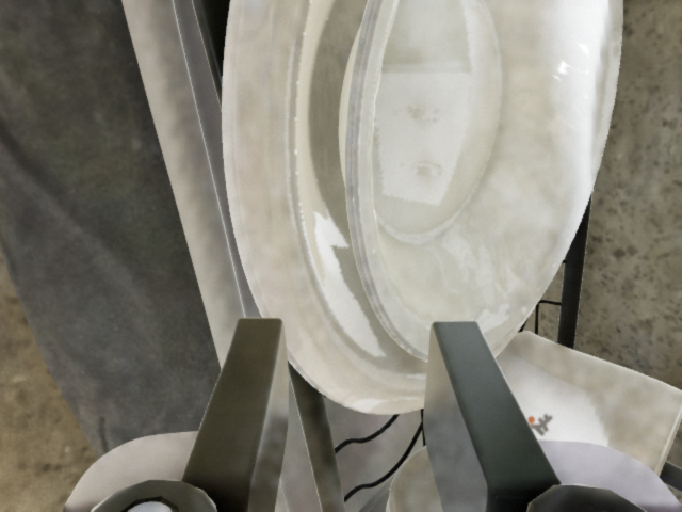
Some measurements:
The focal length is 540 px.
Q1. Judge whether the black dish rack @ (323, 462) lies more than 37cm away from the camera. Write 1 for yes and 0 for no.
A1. 0

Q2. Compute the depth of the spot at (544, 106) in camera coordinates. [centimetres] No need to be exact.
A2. 25cm

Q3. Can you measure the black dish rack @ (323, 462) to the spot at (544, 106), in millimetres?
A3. 188mm

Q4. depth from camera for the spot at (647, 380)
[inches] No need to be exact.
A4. 12in

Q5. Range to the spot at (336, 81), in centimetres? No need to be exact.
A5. 18cm

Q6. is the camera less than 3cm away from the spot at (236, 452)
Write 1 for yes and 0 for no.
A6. 0

